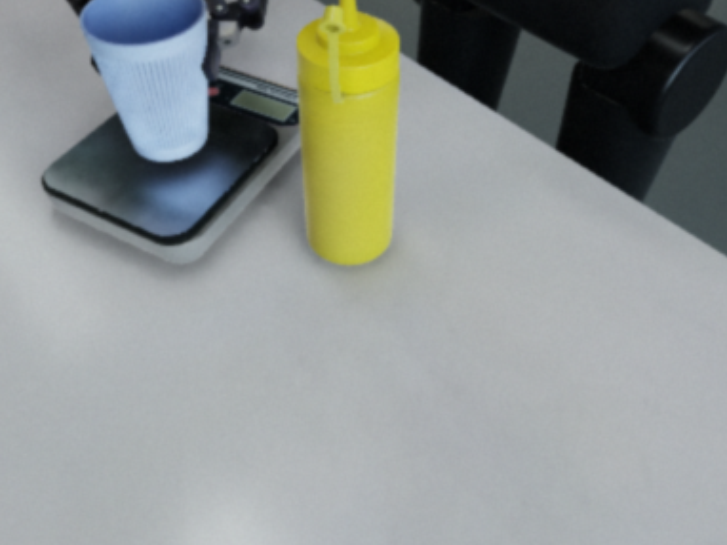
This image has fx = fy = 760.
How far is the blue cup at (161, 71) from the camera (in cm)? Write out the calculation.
Actual span ≈ 6.8 cm
Edge pixels: (99, 71), (203, 71)
Apparent span = 203 - 99 = 104 px
Depth = focal length * actual span / apparent span = 760 * 6.8 / 104 = 49.7 cm
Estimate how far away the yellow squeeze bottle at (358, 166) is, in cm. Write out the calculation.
Actual span ≈ 6.0 cm
Edge pixels: (303, 166), (395, 166)
Apparent span = 395 - 303 = 92 px
Depth = focal length * actual span / apparent span = 760 * 6.0 / 92 = 49.6 cm
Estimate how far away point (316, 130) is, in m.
0.463
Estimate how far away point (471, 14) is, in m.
0.873
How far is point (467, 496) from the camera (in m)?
0.419
